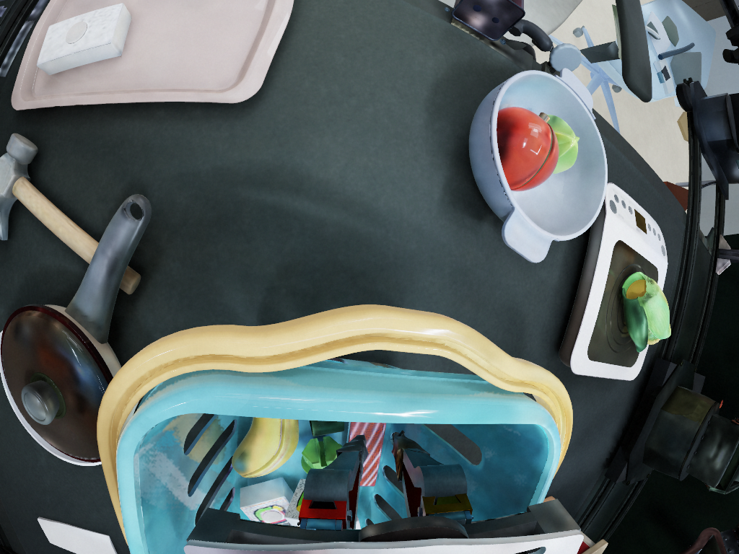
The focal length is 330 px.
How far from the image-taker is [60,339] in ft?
0.41

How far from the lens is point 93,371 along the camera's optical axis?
0.13 meters

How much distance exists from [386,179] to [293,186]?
6.1cm

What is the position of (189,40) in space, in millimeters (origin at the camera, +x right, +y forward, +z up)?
(-123, 161, 162)

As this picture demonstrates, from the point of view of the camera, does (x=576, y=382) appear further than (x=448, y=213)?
Yes

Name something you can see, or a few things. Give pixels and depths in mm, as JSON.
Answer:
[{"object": "small white block", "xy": [94, 27], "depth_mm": 121}, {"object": "hammer", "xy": [11, 176], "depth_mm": 119}, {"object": "brown lid", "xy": [56, 348], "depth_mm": 124}]

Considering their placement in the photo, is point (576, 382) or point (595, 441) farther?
point (595, 441)

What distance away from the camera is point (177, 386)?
7.7cm

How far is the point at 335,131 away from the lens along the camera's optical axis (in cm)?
19.9

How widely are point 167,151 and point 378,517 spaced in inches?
12.28

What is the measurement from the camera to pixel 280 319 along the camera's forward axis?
0.20 m

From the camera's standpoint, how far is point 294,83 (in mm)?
188

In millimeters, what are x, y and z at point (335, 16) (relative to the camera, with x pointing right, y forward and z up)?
(-24, 187, 189)

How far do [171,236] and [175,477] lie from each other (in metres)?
0.14

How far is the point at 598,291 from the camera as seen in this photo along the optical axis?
9.29 inches

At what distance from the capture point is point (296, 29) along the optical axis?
0.18 metres

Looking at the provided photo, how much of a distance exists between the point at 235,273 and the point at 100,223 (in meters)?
0.10

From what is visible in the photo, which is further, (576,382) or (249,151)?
(576,382)
